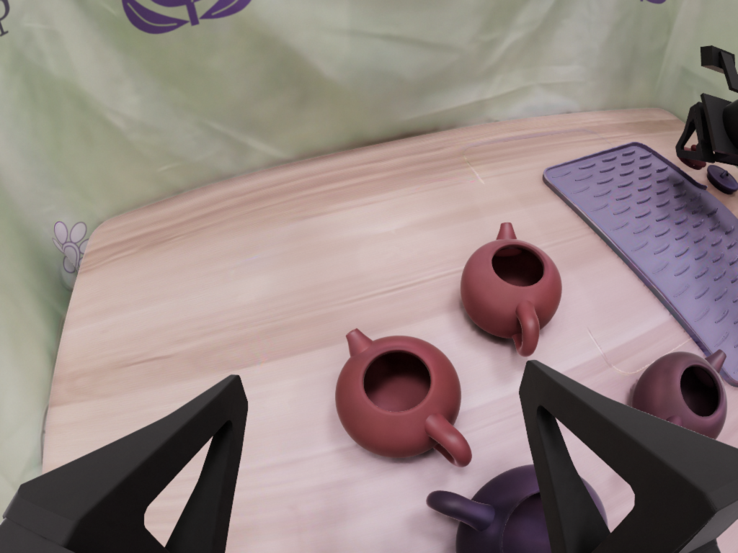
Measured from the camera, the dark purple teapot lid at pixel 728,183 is 36 cm away.
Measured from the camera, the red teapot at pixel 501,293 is 25 cm away.
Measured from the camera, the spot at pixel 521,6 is 37 cm away.
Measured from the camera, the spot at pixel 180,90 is 35 cm away.
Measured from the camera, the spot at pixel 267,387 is 28 cm away.
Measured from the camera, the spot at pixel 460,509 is 17 cm away.
